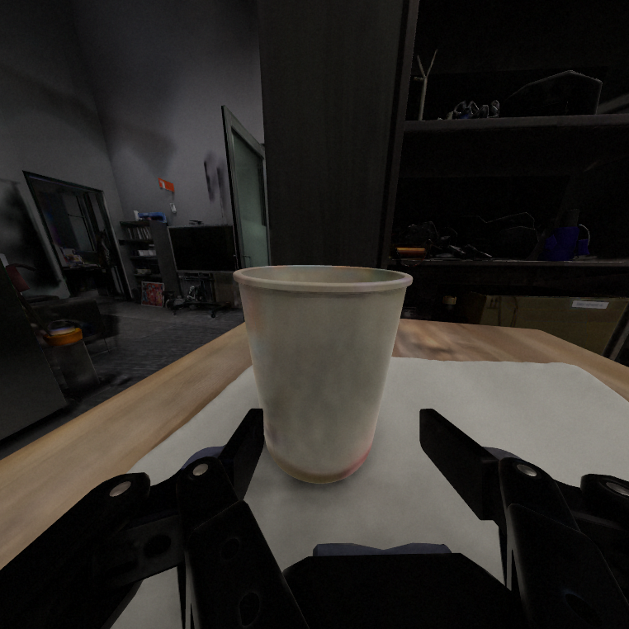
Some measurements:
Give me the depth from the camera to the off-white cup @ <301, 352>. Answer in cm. The depth is 7.8 centimetres.
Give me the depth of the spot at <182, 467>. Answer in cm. The depth is 6.5 centimetres.
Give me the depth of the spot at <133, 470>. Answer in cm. The depth is 11.3 centimetres.
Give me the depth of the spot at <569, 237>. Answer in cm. The depth is 72.5 centimetres.
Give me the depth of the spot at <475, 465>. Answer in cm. The depth is 6.7 centimetres.
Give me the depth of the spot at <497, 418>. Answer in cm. The depth is 15.4 centimetres.
